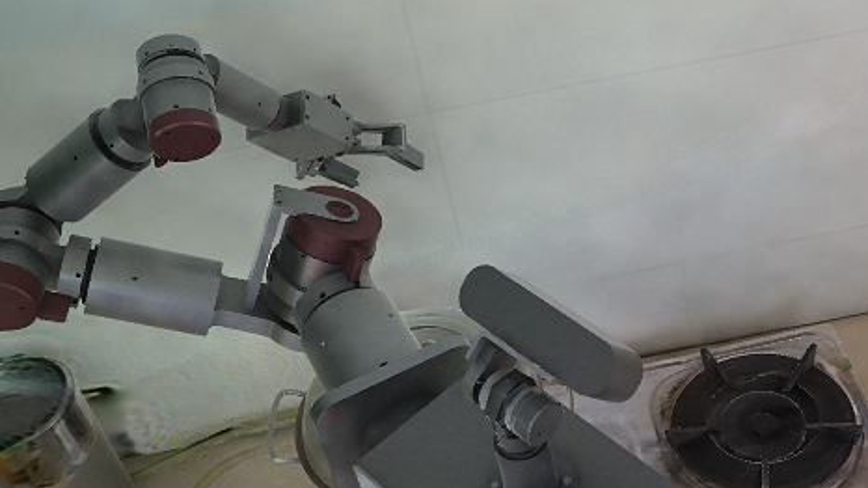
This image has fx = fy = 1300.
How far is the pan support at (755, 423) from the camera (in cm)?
167.3
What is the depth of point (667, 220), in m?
1.758
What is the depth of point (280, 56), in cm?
147.5
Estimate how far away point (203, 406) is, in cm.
185.3
